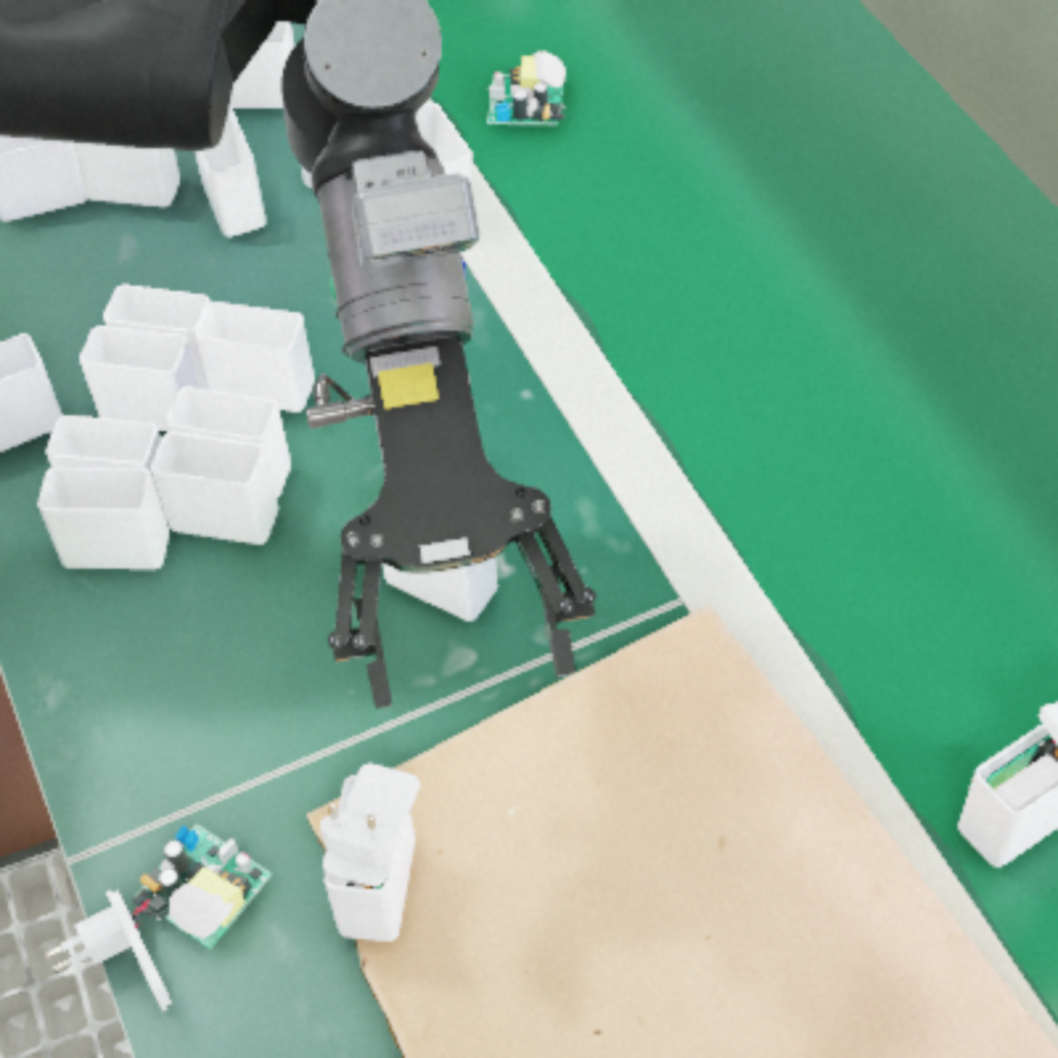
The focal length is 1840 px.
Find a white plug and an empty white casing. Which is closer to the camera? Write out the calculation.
White plug: pixel (371, 802), depth ≈ 86.5 cm
Empty white casing: pixel (239, 178), depth ≈ 115.8 cm
Comparison: 86.5 < 115.8
Closer to the camera: white plug
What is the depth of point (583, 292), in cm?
114.7
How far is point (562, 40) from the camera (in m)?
1.292
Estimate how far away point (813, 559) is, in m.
1.013
